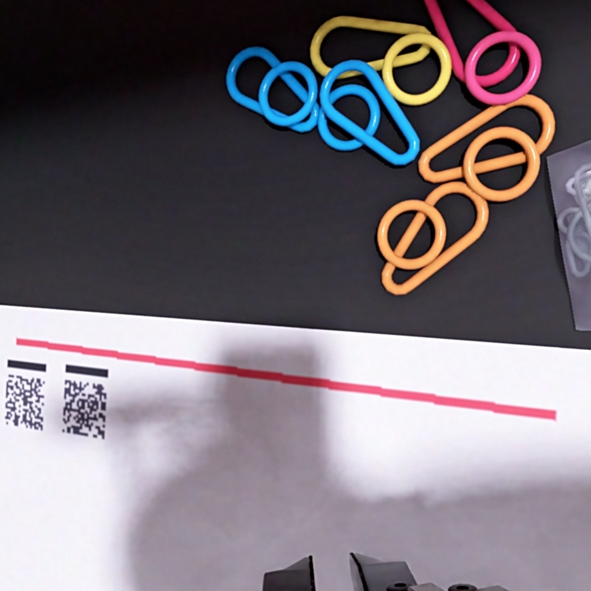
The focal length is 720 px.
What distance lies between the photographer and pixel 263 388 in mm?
279

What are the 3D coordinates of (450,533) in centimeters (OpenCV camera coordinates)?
(5.3, 8.2, 24.9)

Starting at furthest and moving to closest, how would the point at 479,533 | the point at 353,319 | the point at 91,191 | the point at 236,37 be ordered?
1. the point at 91,191
2. the point at 236,37
3. the point at 353,319
4. the point at 479,533

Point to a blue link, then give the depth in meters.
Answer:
(339, 92), 0.267 meters

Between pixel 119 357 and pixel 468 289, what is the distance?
15.0 cm

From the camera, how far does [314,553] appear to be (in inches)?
10.59

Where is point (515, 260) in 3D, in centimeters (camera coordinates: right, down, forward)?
(7.4, -1.2, 24.5)

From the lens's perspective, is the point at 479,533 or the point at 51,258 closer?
the point at 479,533

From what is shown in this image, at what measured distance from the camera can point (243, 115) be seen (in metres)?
0.288

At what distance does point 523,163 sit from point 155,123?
152 mm

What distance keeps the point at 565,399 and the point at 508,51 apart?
0.387 ft

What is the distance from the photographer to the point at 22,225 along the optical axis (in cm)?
33.4

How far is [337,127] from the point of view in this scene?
27.1 cm

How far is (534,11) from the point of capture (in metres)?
0.244

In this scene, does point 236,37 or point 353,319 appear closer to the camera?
point 353,319

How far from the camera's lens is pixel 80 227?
320mm

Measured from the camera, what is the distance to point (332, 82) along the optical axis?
0.265 metres

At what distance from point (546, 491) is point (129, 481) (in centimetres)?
16.8
